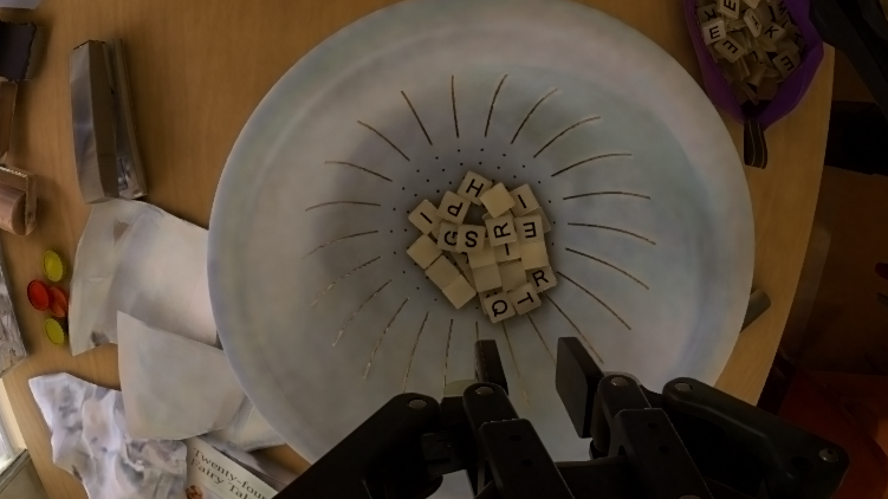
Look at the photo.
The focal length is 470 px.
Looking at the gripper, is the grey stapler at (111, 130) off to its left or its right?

Left.

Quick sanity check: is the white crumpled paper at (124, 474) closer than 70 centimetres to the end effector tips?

Yes.

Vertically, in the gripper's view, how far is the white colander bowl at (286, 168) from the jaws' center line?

Up: 7.2 centimetres.

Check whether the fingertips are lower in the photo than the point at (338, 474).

No.

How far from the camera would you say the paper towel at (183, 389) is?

36.2 centimetres.

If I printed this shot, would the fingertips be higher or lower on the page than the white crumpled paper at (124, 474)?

Higher.

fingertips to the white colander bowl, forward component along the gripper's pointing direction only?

4.8 centimetres.

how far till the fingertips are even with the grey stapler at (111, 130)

16.1 centimetres.

